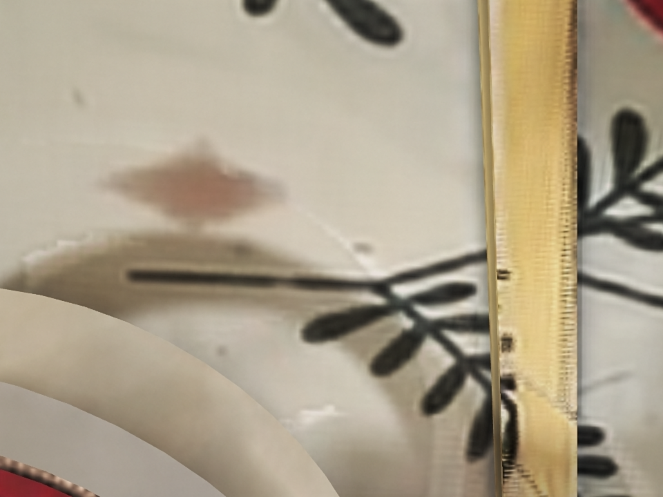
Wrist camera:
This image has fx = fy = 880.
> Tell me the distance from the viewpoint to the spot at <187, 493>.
Depth: 80 mm.
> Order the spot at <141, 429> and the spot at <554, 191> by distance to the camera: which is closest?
Going with the spot at <141, 429>.
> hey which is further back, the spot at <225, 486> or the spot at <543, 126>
That's the spot at <543, 126>.
